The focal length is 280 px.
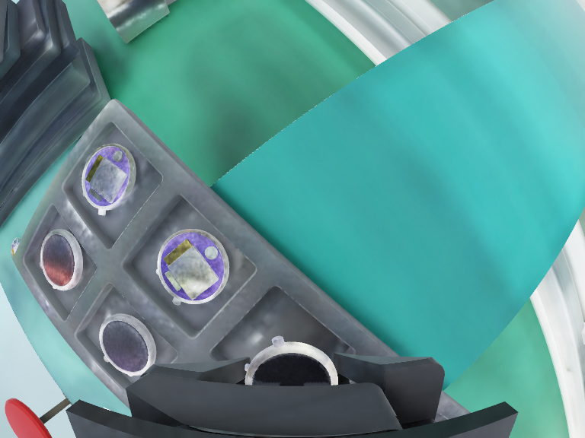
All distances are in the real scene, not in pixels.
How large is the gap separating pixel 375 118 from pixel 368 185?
4.9cm

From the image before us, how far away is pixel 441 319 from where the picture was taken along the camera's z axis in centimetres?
17.8

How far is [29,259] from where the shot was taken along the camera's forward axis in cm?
15.7

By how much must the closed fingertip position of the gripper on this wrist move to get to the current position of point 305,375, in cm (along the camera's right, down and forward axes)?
(0.6, -0.7, -2.0)

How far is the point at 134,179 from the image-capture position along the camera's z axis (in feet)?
0.533

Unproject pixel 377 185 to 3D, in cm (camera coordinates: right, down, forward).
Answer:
(5.6, -2.2, 18.1)

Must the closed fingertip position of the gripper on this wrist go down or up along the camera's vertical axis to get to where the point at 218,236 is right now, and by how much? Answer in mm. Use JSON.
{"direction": "up", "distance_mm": 70}

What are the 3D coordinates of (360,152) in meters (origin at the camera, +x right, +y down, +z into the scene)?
(0.045, -0.044, 0.181)

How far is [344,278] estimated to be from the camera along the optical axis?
178mm

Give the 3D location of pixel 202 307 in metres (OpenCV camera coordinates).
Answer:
(-0.056, 0.055, 0.163)

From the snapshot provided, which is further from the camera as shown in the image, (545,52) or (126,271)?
(545,52)

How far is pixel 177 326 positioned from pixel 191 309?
0.015m

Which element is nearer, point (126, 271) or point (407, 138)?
point (126, 271)

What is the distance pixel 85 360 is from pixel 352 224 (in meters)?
0.215

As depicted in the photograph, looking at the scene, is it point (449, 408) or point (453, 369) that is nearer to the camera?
point (449, 408)

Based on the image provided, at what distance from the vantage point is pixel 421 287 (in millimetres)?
179

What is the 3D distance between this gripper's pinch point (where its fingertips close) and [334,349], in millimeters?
36

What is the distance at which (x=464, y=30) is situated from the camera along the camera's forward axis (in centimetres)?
18.8

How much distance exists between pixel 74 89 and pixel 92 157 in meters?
0.202

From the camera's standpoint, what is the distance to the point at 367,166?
0.181 m

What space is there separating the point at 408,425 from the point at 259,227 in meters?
0.139

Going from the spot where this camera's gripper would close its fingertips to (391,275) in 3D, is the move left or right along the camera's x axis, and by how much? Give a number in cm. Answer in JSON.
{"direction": "right", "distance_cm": 6.6}

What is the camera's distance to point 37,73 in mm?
199

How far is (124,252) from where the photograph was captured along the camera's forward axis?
152mm

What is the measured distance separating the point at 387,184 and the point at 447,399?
0.529 feet
